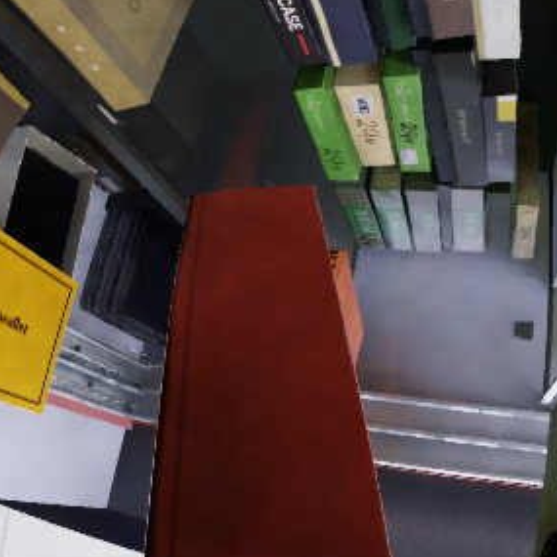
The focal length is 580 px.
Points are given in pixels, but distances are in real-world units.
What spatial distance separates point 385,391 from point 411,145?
236 millimetres

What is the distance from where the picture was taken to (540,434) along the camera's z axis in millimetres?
468

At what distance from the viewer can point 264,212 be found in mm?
126

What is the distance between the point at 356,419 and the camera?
77 millimetres

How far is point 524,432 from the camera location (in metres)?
0.47

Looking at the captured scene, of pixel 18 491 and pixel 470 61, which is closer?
pixel 470 61

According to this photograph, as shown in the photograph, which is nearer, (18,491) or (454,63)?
(454,63)

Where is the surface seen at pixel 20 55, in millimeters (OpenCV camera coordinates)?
(-81, -72, 162)

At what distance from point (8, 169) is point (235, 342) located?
38.0cm

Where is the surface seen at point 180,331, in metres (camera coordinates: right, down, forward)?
(-0.016, 0.009, 0.095)

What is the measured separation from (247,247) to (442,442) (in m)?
0.43

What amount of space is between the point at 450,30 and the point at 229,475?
0.983ft

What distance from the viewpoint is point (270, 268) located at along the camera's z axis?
4.25 inches

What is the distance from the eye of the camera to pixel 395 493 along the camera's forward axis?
20.32 inches

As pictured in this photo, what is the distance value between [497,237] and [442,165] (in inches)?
4.52

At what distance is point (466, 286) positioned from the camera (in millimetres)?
556

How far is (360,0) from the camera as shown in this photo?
30.7 centimetres

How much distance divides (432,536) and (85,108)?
474 mm

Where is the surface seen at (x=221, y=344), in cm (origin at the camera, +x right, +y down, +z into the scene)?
(-0.9, 1.1, 9.1)

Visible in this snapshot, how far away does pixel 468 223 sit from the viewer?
1.617 ft
